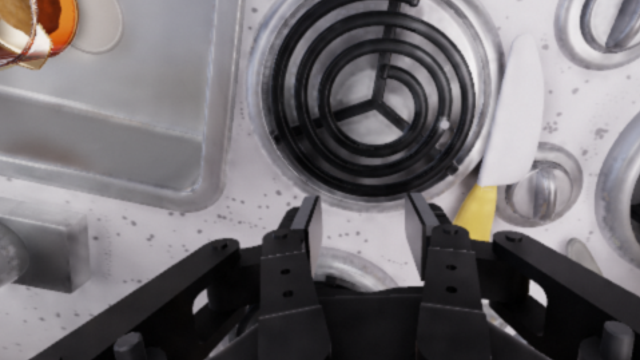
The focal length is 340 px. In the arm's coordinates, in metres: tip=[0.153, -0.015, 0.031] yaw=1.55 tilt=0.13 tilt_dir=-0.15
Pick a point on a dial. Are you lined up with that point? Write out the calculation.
Dial: pixel (629, 12)
Going straight down, the gripper lands at: (363, 190)
Error right in the image ≈ 0.118 m
Error up in the image ≈ 0.083 m
Image right, in the arm's axes = (cos(yaw), sin(yaw)) = (cos(1.55), sin(1.55)) = (0.021, 1.000)
Image up, in the arm's axes = (-sin(yaw), cos(yaw)) = (-1.000, 0.021)
Move = error right * image right + error up * image up = 0.118 * (0.021, 1.000) + 0.083 * (-1.000, 0.021) = (-0.081, 0.120) m
Goal = tip + move = (0.153, -0.015) + (-0.081, 0.120) = (0.072, 0.105) m
Distance to move = sqrt((-0.081)^2 + 0.120^2) = 0.145 m
Lined up (within 0.02 m)? 0.145 >= 0.02, so no
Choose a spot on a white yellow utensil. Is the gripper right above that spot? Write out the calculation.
White yellow utensil: pixel (509, 135)
Going straight down, the gripper lands at: (363, 190)
Error right in the image ≈ 0.073 m
Error up in the image ≈ 0.028 m
Image right, in the arm's axes = (cos(yaw), sin(yaw)) = (cos(1.55), sin(1.55)) = (0.021, 1.000)
Image up, in the arm's axes = (-sin(yaw), cos(yaw)) = (-1.000, 0.021)
Move = error right * image right + error up * image up = 0.073 * (0.021, 1.000) + 0.028 * (-1.000, 0.021) = (-0.026, 0.074) m
Goal = tip + move = (0.153, -0.015) + (-0.026, 0.074) = (0.127, 0.059) m
Distance to move = sqrt((-0.026)^2 + 0.074^2) = 0.078 m
Lined up (within 0.02 m)? 0.078 >= 0.02, so no
